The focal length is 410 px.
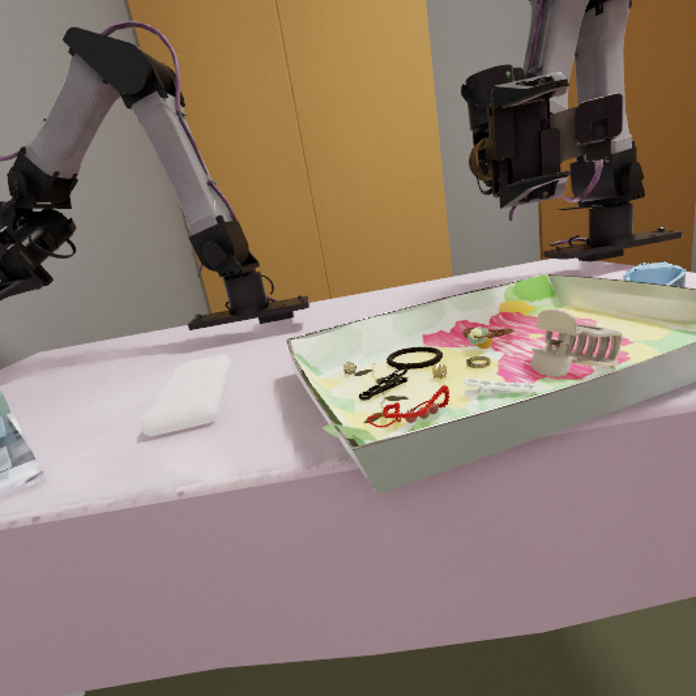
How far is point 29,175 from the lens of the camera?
2.036 feet

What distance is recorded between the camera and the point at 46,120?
605 mm

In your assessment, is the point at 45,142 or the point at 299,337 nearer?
the point at 299,337

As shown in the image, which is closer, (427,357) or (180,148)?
(427,357)

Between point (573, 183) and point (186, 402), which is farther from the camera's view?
point (573, 183)

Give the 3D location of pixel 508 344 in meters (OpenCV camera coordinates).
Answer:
(0.168, -0.004, 0.434)

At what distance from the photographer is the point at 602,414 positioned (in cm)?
28.7

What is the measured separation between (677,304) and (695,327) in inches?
1.02

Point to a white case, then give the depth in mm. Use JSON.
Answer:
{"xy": [182, 389], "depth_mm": 423}

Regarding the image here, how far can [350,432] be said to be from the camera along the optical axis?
10.52 inches

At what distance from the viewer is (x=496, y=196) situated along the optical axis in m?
0.481

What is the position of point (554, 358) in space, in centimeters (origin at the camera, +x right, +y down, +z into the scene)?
(17.0, 0.9, 34.5)

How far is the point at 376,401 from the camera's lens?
0.356 metres

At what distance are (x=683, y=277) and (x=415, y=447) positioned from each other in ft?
1.472

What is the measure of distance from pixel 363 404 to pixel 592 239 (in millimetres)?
579

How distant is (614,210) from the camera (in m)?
0.667

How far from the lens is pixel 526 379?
0.350 m

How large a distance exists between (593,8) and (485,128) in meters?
0.252
